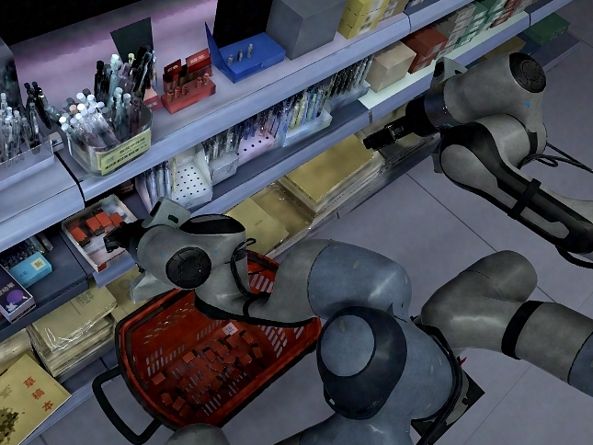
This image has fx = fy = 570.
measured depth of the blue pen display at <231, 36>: 1.1 meters
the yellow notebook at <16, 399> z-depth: 1.3 meters
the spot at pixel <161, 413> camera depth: 1.2 meters
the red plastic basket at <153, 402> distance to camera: 1.2 meters
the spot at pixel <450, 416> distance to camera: 1.3 meters
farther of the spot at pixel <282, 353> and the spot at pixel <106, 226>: the spot at pixel <282, 353>
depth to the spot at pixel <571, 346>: 0.9 meters
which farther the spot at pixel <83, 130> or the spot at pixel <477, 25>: the spot at pixel <477, 25>
